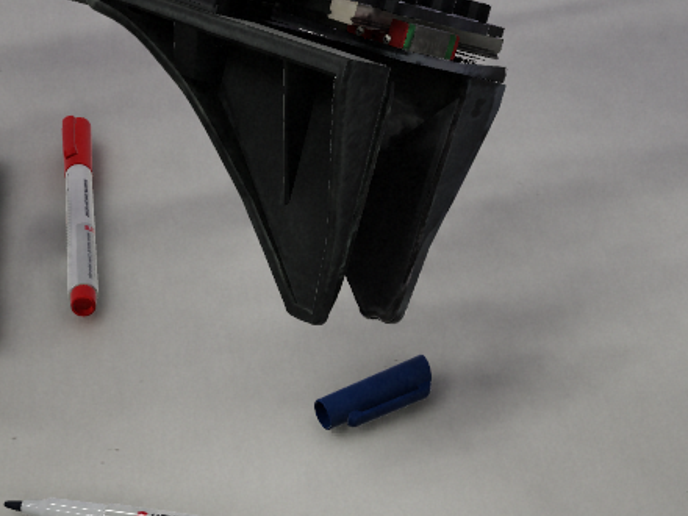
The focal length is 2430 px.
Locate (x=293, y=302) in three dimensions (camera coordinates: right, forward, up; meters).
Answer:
(-0.015, 0.711, -0.013)

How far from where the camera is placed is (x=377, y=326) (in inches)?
33.45

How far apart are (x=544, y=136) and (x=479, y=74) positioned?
0.234 m

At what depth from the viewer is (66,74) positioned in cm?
104.9

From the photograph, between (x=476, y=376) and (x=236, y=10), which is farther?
(x=476, y=376)

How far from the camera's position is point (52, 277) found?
89.8 centimetres

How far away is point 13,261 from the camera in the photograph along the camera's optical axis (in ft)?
2.987

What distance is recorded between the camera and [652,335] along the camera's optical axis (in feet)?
2.721

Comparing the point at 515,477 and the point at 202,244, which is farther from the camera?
the point at 202,244

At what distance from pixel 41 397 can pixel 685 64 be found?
32.9 cm

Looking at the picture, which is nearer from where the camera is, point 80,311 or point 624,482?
point 624,482

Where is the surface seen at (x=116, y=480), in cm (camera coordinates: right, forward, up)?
(-7.3, 78.1, -7.2)

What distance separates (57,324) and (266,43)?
0.209 metres

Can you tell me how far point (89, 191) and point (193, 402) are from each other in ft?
0.481

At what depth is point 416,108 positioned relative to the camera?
0.738 m

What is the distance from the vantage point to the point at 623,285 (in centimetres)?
85.9

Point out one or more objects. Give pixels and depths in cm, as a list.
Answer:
- red pen cap (77, 154): 95.6 cm
- blue pen cap (352, 399): 79.3 cm

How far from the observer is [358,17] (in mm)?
686
